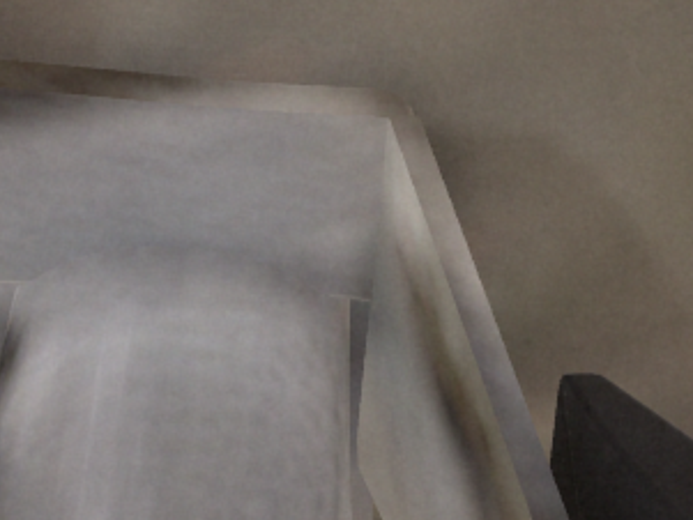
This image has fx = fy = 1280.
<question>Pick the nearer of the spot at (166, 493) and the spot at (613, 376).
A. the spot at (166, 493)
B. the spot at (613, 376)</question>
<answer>A. the spot at (166, 493)</answer>
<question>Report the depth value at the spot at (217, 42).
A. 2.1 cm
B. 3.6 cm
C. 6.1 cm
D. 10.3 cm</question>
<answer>D. 10.3 cm</answer>
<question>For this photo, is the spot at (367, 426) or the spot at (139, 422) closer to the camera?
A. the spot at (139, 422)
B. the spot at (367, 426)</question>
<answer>A. the spot at (139, 422)</answer>
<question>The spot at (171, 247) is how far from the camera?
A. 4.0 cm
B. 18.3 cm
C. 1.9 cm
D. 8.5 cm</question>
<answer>D. 8.5 cm</answer>
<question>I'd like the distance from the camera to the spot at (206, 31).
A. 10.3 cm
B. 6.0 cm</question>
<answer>A. 10.3 cm</answer>
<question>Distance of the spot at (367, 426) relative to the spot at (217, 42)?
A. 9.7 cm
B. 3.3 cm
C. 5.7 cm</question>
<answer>B. 3.3 cm</answer>
